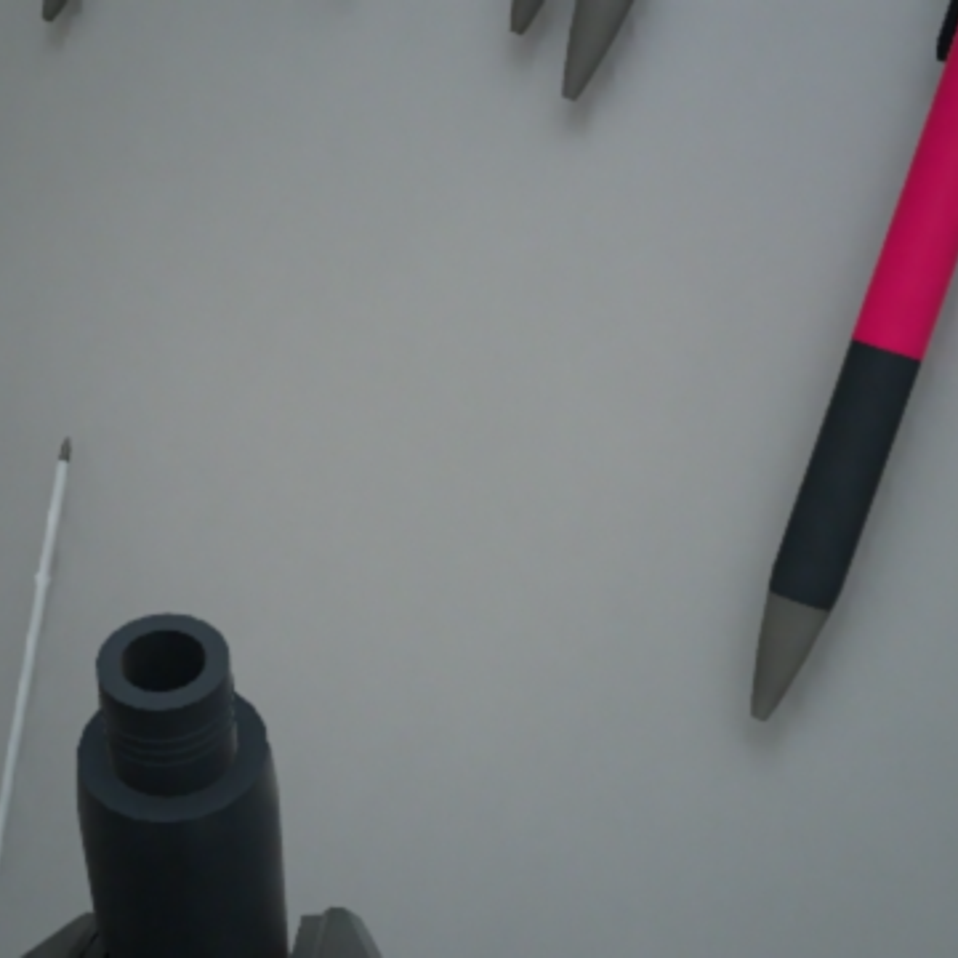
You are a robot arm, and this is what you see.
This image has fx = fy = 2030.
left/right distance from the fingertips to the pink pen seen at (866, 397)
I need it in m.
I'd say 0.072 m to the right.
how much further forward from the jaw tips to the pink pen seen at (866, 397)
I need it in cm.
14.3 cm.
